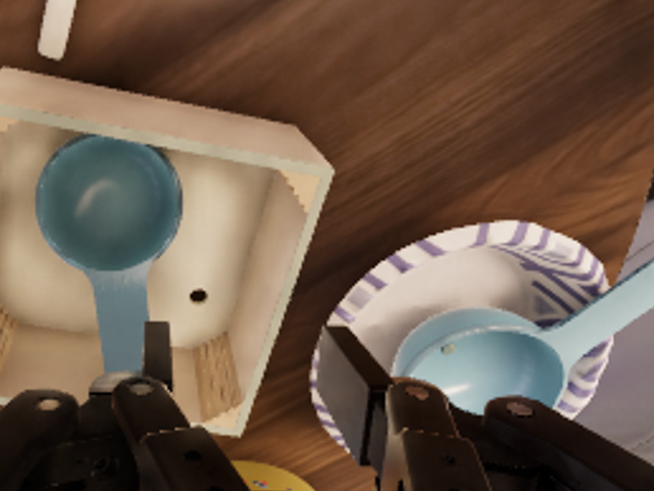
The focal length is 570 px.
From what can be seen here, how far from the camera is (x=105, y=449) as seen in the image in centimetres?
10.6

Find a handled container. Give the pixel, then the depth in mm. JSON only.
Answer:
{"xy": [520, 368], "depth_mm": 348}

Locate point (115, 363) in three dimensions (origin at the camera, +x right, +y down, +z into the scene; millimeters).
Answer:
(-92, 50, 229)

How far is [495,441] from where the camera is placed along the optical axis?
12.9cm

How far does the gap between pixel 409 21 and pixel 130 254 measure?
15.6 centimetres

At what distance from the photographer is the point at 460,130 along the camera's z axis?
29.4 cm

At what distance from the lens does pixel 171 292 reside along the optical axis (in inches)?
11.11

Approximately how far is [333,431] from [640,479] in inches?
8.30

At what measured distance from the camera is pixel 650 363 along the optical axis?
53.96 inches

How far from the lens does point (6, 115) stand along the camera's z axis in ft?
0.56

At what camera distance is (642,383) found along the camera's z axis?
139.4 centimetres

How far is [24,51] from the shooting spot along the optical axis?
0.22 metres

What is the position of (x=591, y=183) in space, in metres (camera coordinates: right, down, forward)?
(0.118, -0.031, 0.328)
